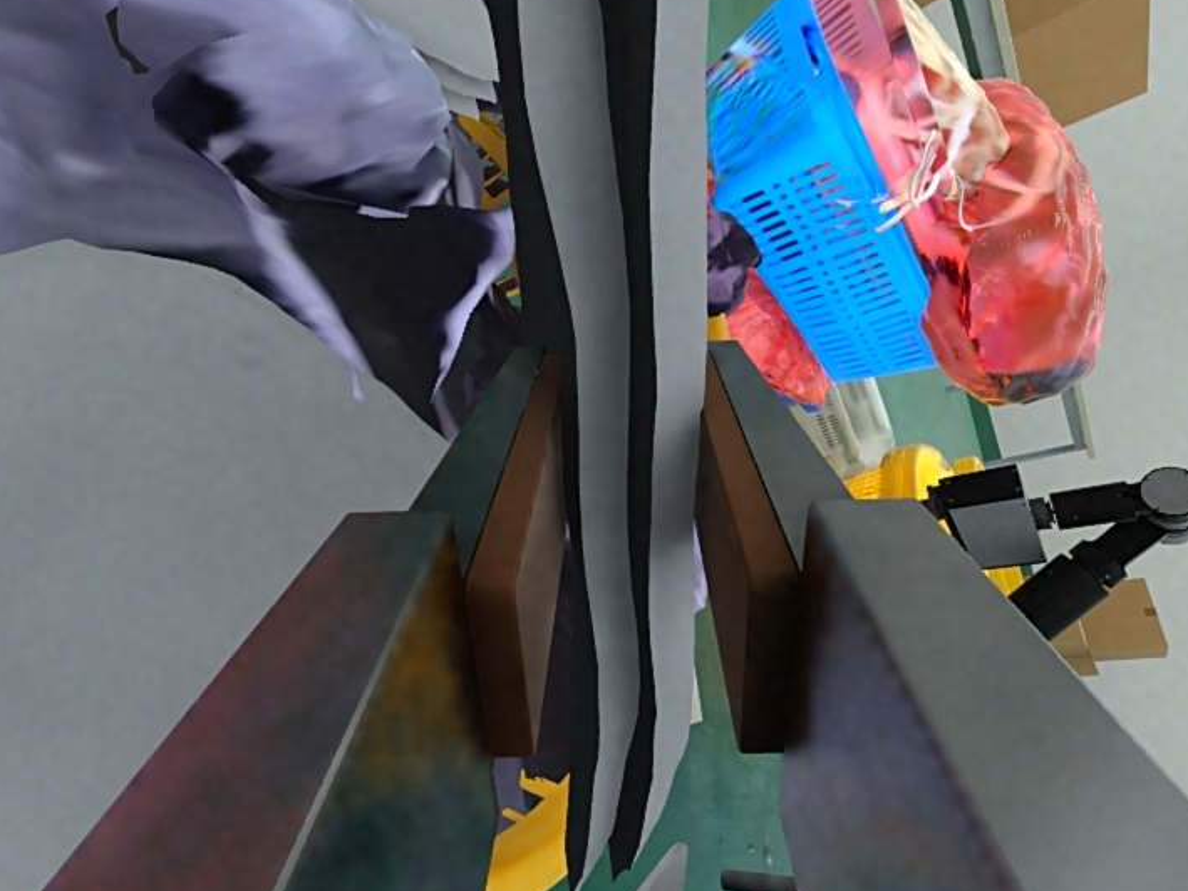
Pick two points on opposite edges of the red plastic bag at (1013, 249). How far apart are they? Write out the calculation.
Actual size ~ 39.0 cm
Edge pixels: (1013, 82), (1013, 403)
Size in the image = 403 - 82 = 321 px
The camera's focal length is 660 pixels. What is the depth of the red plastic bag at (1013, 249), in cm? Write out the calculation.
Depth = focal length * actual size / size in the image = 660 * 39.0 / 321 = 80.2 cm
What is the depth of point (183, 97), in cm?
20.9
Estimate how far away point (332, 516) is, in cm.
17.7
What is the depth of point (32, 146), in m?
0.160
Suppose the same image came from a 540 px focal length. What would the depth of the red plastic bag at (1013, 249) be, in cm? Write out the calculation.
Depth = focal length * actual size / size in the image = 540 * 39.0 / 321 = 65.6 cm
